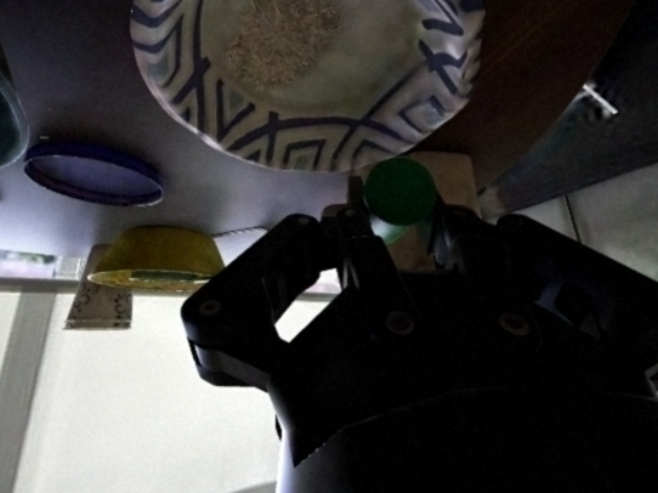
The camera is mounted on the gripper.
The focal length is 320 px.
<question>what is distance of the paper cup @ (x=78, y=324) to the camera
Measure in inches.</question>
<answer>About 17.9 inches.</answer>
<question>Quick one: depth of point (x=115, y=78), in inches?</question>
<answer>Close to 7.0 inches.</answer>
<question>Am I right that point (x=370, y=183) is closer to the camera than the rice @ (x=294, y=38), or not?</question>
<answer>Yes.</answer>
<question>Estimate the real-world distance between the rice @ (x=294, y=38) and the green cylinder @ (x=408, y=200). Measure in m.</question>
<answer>Around 0.099 metres.</answer>
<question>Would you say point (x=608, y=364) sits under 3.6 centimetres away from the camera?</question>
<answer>No.</answer>
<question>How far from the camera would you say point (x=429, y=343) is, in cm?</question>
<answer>7.7 centimetres or so.</answer>
